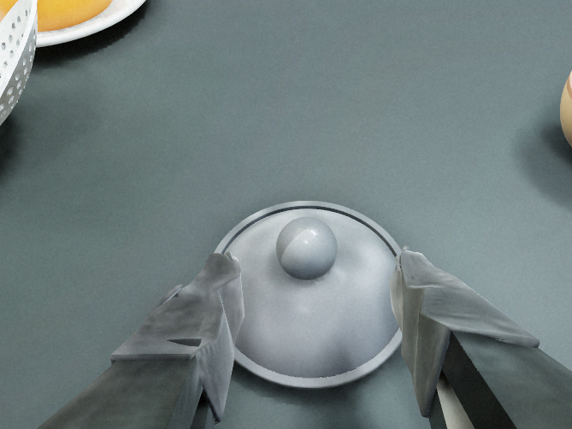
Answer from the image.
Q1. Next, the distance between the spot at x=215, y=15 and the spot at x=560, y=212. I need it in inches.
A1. I'd say 6.8 inches.

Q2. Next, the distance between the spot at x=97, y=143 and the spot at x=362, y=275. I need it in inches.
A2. I'd say 4.4 inches.

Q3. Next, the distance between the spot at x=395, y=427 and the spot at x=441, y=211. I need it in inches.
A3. I'd say 2.7 inches.

